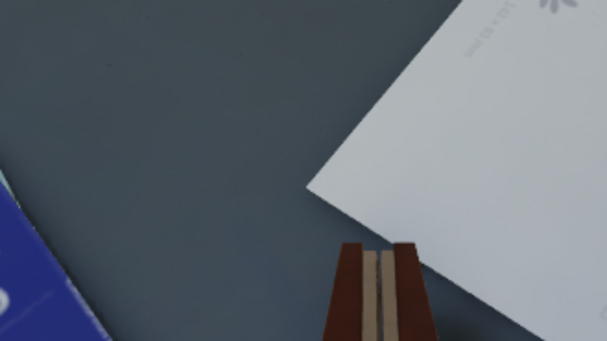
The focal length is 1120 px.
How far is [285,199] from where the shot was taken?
229mm

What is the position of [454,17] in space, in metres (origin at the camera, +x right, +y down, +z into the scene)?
(0.033, -0.033, 0.240)

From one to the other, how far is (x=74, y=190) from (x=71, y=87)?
27mm

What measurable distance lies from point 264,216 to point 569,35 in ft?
0.24

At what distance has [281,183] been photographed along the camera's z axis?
231 millimetres

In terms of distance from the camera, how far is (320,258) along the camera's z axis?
0.723 feet

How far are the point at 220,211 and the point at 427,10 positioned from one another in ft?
0.21

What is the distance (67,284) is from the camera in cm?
22.4

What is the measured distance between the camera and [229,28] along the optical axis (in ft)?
0.83

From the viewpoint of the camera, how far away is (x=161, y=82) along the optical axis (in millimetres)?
250

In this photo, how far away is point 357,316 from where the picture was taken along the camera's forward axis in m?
0.16

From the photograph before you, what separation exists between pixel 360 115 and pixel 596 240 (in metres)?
0.06

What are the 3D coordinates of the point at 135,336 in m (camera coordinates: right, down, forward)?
(-0.033, 0.032, 0.220)

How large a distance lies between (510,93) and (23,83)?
11.1 cm

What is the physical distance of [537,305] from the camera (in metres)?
0.20

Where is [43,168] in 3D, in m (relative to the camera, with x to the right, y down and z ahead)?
(-0.056, 0.000, 0.245)

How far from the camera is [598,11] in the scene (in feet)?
0.76
